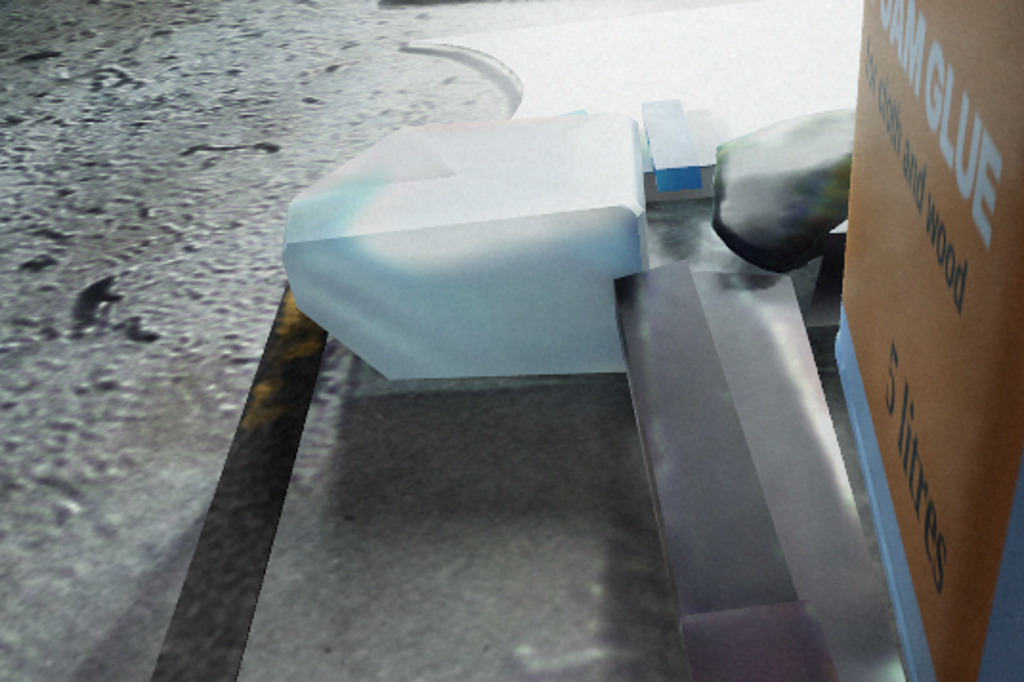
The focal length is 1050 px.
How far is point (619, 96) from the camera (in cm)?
53.3
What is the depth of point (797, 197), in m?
0.369
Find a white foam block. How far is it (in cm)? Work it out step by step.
Pixel: (516, 293)
Endpoints: (281, 254), (647, 241)
Size in the image = sqrt((647 - 281)^2 + (254 - 241)^2) = 366 px
Actual size ≈ 12.0 cm
Depth = focal length * actual size / size in the image = 1050 * 12.0 / 366 = 34.4 cm
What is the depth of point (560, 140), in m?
0.379
